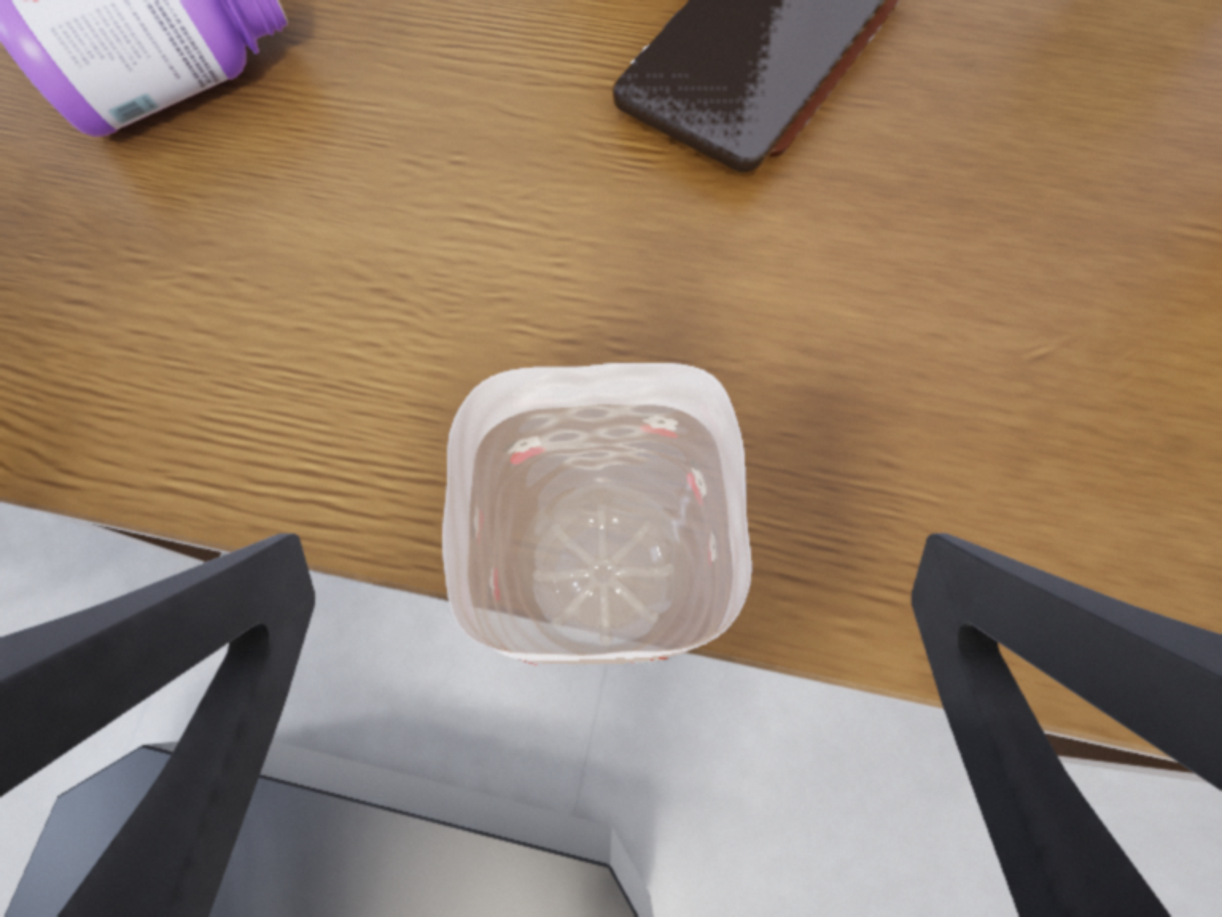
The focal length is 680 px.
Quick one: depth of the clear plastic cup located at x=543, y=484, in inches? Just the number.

8.6

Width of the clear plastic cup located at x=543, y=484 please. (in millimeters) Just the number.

68

